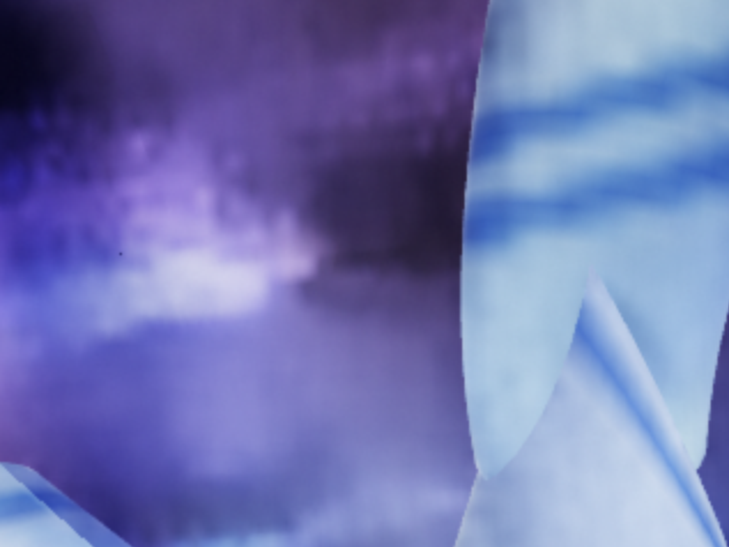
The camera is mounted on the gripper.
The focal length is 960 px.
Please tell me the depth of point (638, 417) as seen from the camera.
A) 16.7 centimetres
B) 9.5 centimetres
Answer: B)
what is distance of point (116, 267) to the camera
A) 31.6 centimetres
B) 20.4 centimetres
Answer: B)
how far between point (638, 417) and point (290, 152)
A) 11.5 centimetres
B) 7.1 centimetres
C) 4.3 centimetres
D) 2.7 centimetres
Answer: A)
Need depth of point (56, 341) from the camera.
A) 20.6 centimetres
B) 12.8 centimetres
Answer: A)
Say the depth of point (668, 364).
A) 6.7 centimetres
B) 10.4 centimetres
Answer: B)
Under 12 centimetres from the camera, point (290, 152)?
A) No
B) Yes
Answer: A)
